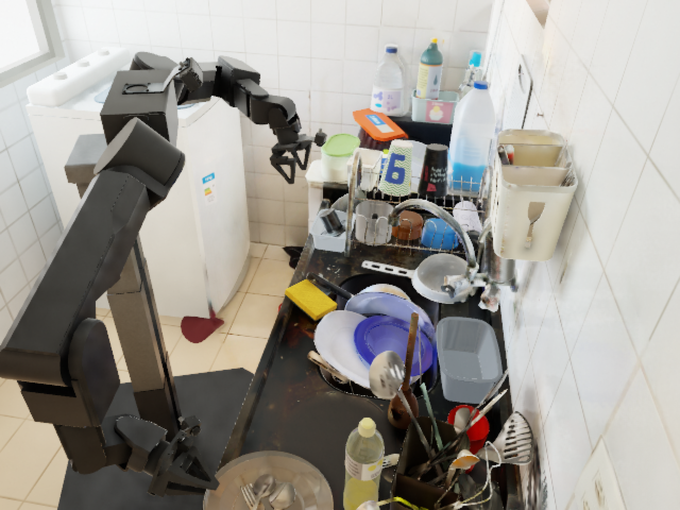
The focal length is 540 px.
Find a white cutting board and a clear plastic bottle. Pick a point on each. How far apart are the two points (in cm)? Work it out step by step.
White cutting board: at (520, 105), depth: about 130.8 cm
Clear plastic bottle: at (391, 71), depth: about 230.9 cm
Offset in the image plane: about 47.2 cm
Depth offset = 230.9 - 130.8 = 100.1 cm
Total distance = sqrt(offset in the image plane^2 + depth offset^2) = sqrt(47.2^2 + 100.1^2) = 110.7 cm
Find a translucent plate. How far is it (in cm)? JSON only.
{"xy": [315, 492], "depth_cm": 93.9}
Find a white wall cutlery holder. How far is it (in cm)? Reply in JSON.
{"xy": [533, 148], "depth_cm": 87.0}
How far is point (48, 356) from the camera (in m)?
0.666
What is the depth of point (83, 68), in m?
2.200
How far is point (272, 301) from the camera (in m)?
2.663
